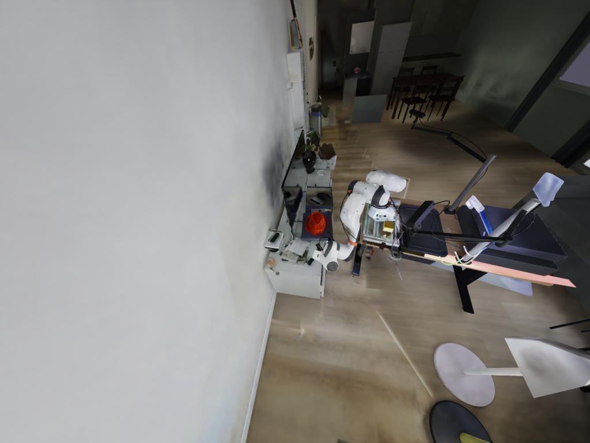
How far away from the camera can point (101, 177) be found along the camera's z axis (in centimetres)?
38.5

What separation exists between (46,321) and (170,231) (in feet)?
0.964

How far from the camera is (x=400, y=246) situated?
127.4 cm

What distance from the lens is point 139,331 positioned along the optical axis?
480 millimetres

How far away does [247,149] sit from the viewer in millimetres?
1077

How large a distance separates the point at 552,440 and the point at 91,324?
8.092 ft

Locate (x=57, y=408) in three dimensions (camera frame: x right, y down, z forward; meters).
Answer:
(-0.456, 0.358, 0.334)

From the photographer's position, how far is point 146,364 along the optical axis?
0.503 metres

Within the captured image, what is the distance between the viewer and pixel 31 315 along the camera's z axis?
0.982 ft

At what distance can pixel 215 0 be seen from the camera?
0.728m

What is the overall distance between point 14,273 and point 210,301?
0.571m

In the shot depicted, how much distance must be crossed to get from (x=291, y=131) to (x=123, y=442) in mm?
2600

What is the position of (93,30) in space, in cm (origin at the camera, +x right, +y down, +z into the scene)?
(-41.9, -39.8, 36.2)

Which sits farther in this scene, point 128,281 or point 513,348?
point 513,348

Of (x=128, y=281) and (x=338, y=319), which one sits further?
(x=338, y=319)

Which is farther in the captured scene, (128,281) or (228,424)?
(228,424)

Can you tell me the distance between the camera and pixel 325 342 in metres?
1.542

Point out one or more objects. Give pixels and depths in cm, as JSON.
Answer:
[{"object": "white pedestal furniture", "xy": [540, 374], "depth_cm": 85.8}, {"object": "dark blue-grey box lid", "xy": [310, 237], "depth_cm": 149.6}, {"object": "potted plant", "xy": [316, 135], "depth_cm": 199.9}, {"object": "black television", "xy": [293, 180], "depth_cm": 139.2}]
